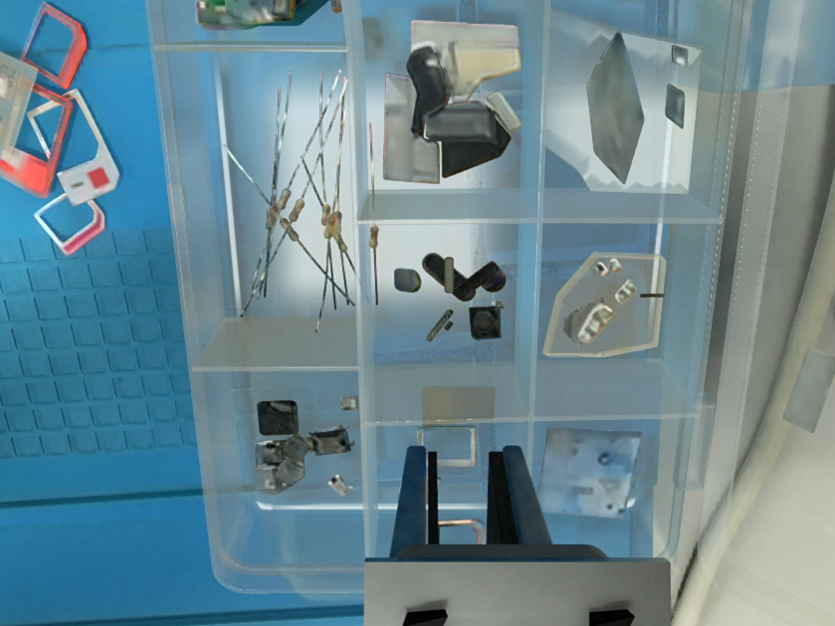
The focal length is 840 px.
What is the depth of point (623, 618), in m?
0.07
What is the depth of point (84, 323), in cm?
22.8
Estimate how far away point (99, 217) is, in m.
0.21
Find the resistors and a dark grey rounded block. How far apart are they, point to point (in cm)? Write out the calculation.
Resistors: pixel (335, 217), depth ≈ 18.6 cm
Dark grey rounded block: pixel (483, 138), depth ≈ 19.1 cm
Gap across the image ≈ 3.8 cm
Depth gap = 19.1 - 18.6 = 0.5 cm
Total distance = sqrt(gap across the image^2 + depth gap^2) = sqrt(3.8^2 + 0.5^2) = 3.8 cm
